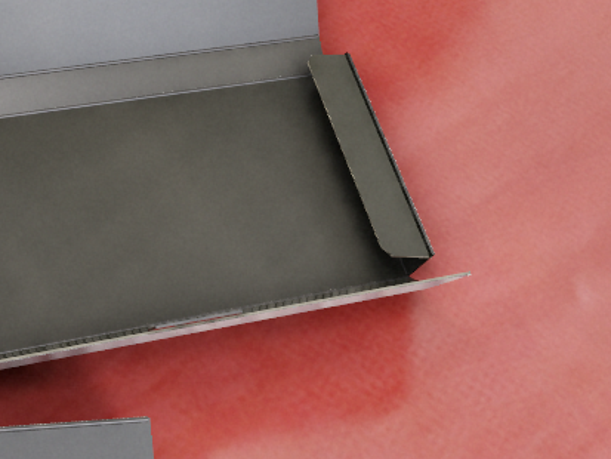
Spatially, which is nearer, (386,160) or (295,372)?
(295,372)

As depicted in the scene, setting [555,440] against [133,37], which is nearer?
[555,440]

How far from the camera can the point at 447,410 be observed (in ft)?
1.239

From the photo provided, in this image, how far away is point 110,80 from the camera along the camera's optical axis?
42.6 cm

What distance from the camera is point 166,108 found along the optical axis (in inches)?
16.81

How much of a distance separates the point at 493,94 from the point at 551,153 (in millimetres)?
33

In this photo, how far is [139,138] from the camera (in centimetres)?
41.8

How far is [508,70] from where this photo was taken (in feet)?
1.530

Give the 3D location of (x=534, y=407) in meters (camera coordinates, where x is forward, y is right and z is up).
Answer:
(0.383, 0.074, -0.057)

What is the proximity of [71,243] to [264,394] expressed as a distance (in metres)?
0.082

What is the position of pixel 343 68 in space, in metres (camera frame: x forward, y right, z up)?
(0.437, 0.014, 0.059)

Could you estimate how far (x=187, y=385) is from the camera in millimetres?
368

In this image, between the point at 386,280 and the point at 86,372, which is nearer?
the point at 86,372

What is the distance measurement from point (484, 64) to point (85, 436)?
0.240m

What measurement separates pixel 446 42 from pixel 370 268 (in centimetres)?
11.5

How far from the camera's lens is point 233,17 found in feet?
1.434

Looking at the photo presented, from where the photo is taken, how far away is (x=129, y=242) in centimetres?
39.3
